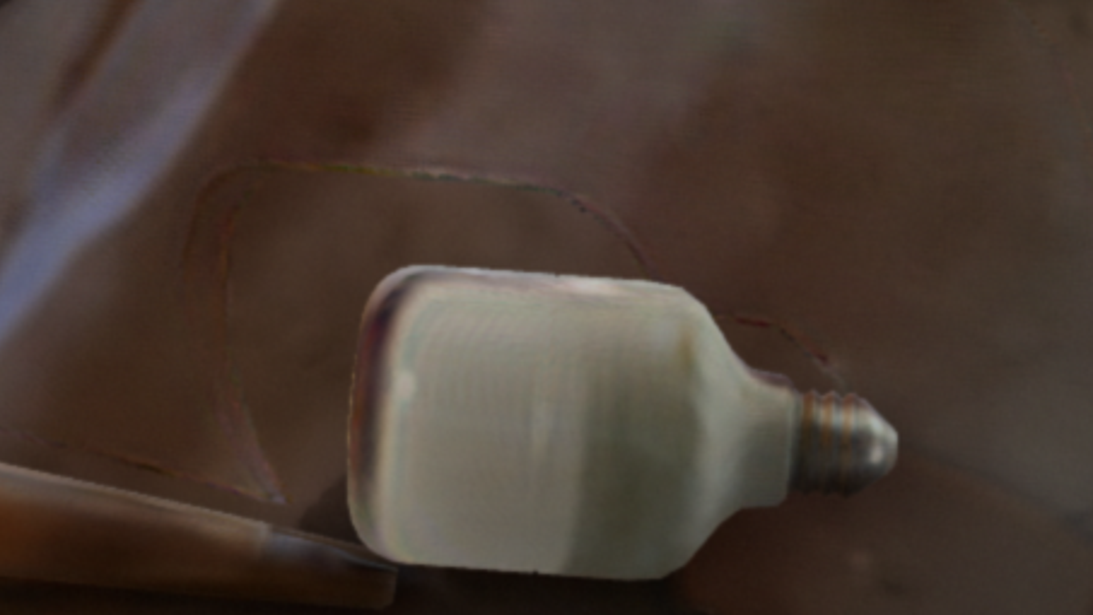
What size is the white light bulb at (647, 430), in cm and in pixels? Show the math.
Actual size ≈ 13.5 cm
Endpoints: (350, 409), (896, 449)
Size in the image = √((896 − 350)² + (449 − 409)²) = 547 px
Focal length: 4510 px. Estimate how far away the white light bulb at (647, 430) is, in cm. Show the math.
Distance from the camera = focal length × actual size ÷ size in the image = 4510 × 13.5 ÷ 547 = 111.3 cm
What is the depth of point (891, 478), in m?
1.15
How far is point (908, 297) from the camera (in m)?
1.18
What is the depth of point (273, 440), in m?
1.16
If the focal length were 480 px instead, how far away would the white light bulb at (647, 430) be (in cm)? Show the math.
Distance from the camera = focal length × actual size ÷ size in the image = 480 × 13.5 ÷ 547 = 11.8 cm
